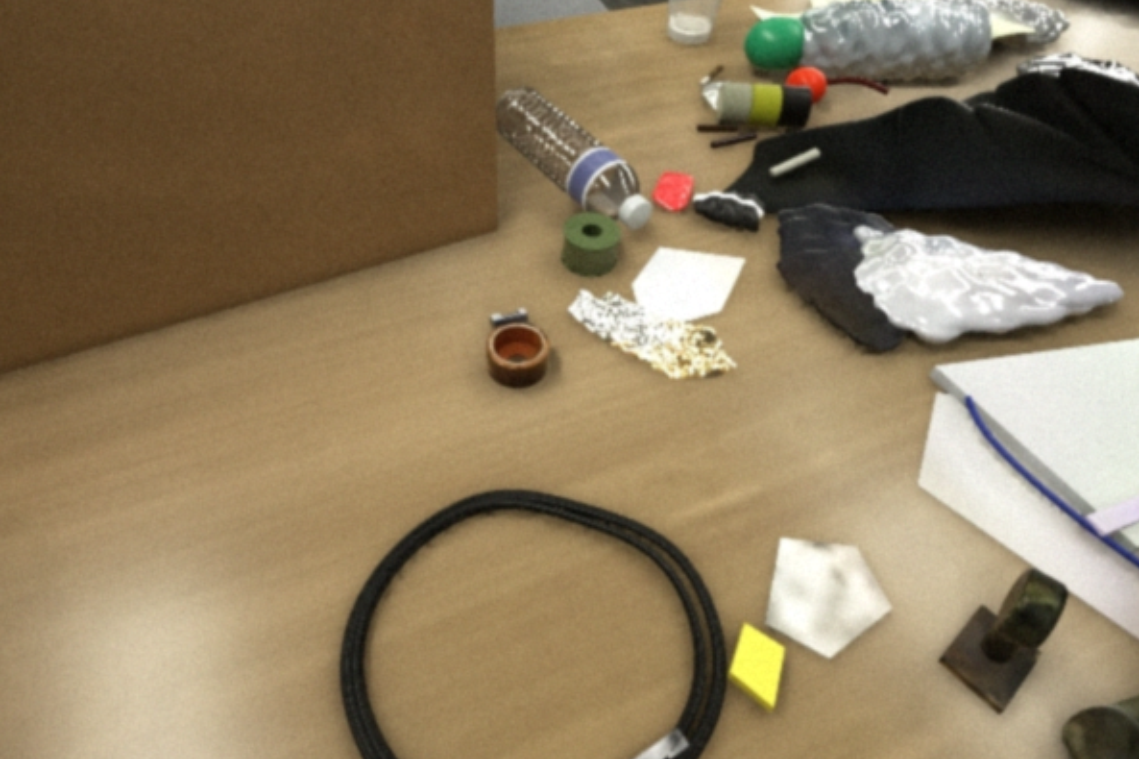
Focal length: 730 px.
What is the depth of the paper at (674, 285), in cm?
63.1
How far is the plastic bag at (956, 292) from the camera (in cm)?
60.8
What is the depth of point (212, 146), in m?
0.50
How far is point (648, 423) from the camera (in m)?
0.53
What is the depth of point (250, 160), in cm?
52.3
